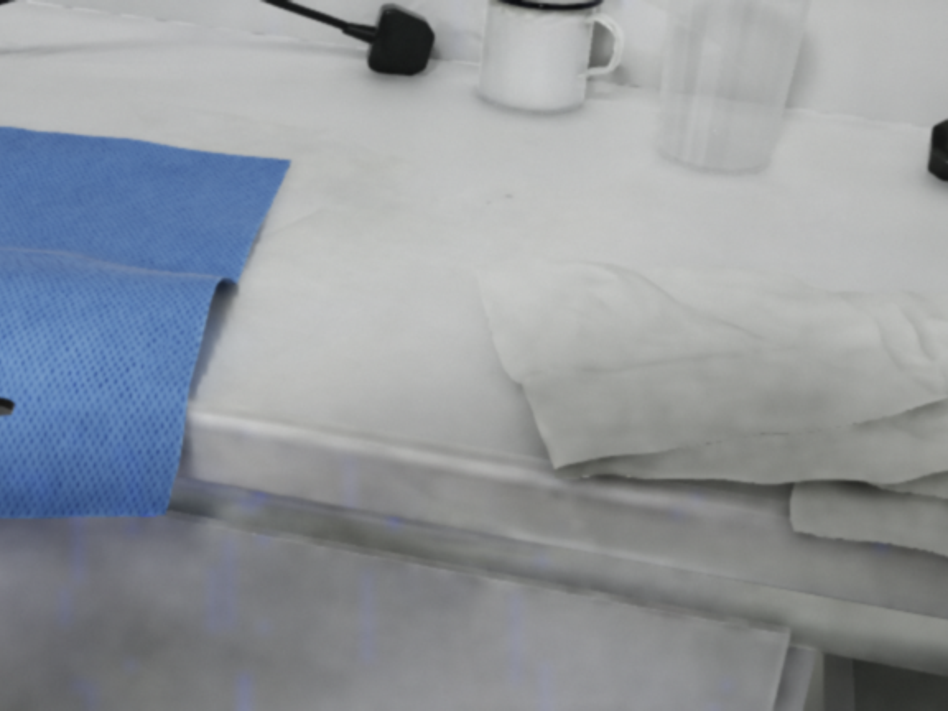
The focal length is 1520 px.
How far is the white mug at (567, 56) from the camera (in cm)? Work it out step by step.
Physical size ≈ 10.2 cm
Endpoints: (480, 56), (620, 56)
Apparent size = 620 - 480 = 140 px
Depth = focal length × physical size / apparent size = 1520 × 10.2 / 140 = 110.7 cm
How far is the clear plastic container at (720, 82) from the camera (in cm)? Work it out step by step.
Physical size ≈ 8.4 cm
Endpoints: (661, 77), (788, 88)
Apparent size = √((788 - 661)² + (88 - 77)²) = 127 px
Depth = focal length × physical size / apparent size = 1520 × 8.4 / 127 = 100.5 cm
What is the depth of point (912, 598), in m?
0.658
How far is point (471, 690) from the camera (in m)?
0.738
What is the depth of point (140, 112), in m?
1.037
